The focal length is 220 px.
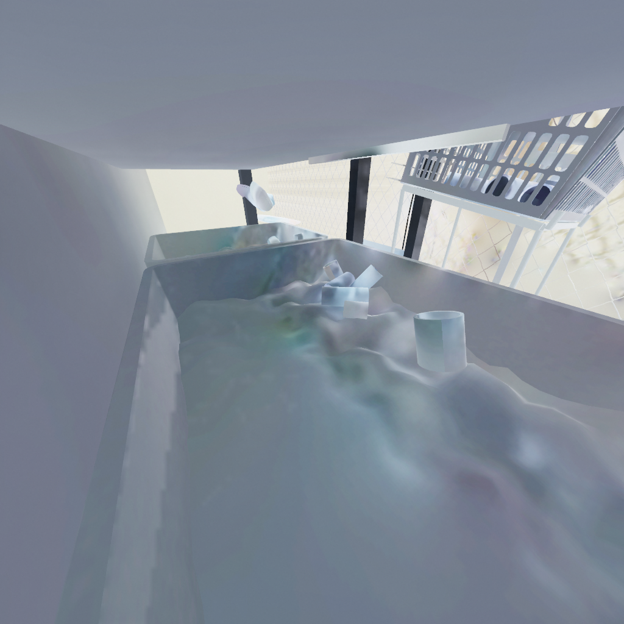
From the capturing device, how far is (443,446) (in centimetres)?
20.1

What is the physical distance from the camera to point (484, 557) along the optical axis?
0.133 meters

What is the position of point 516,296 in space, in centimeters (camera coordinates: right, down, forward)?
(25.1, -1.9, 26.9)

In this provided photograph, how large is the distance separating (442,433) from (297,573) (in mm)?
164

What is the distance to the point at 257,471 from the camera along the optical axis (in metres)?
0.183

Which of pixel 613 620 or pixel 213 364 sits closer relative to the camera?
pixel 613 620

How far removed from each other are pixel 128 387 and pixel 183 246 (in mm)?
642

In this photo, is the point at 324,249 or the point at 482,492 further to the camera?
the point at 324,249

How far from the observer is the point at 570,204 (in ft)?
1.132

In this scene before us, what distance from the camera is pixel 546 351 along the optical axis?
256 mm

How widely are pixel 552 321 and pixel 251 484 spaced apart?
349 mm

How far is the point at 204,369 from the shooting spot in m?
0.272

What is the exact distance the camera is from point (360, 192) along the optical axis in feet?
2.133

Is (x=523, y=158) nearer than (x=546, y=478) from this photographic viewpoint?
No

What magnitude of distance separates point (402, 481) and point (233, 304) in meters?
0.385

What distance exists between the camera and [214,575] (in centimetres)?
13.7

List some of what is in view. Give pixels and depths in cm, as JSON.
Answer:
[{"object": "hollow cylinder", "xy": [434, 353], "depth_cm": 25.5}, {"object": "grey plastic basket", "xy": [582, 195], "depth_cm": 35.7}]

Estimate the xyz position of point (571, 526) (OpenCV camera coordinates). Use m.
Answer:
(0.182, 0.150, 0.153)
